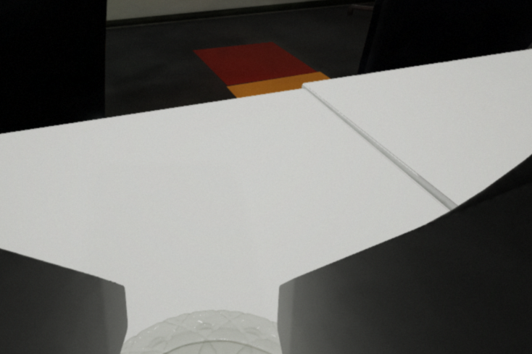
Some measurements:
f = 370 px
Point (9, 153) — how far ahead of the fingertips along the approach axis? approximately 21.5 centimetres
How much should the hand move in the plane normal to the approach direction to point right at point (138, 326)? 3.5 centimetres left / 7.9 centimetres down
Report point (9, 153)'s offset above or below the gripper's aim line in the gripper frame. 3.7 centimetres down
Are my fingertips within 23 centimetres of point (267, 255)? yes
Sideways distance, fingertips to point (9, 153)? 16.6 centimetres left
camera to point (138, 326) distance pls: approximately 18.2 centimetres
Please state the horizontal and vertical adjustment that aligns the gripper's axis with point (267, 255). 3.3 centimetres right / 6.7 centimetres down
